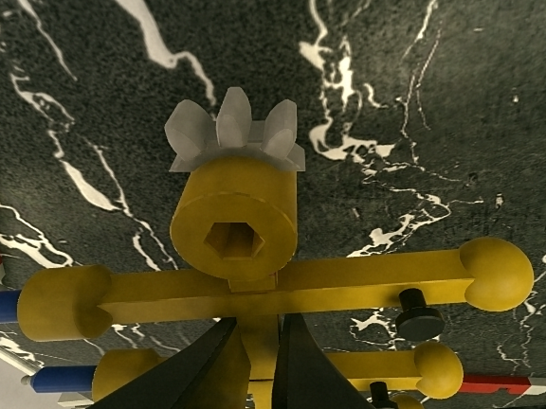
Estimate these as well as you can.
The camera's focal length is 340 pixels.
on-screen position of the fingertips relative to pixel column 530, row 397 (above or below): above
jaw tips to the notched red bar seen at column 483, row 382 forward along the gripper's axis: 3.7 cm
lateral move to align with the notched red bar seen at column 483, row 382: 14.2 cm to the right
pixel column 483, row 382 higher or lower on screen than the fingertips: lower
